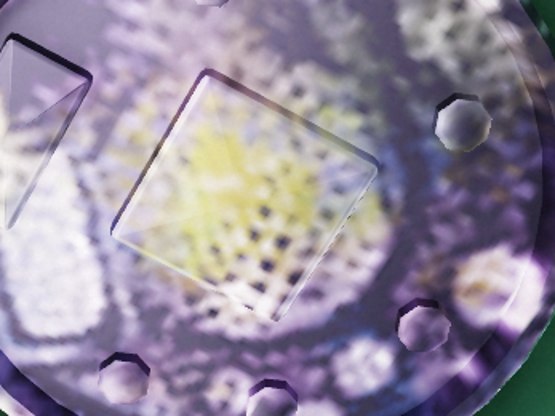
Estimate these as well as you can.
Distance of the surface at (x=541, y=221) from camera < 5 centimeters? nope
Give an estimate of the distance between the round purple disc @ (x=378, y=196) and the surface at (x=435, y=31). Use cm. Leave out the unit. 1.1
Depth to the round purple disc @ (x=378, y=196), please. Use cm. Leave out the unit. 9.1
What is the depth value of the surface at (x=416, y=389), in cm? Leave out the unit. 9.7
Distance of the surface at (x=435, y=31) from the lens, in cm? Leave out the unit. 8.7
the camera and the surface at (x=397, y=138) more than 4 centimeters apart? yep
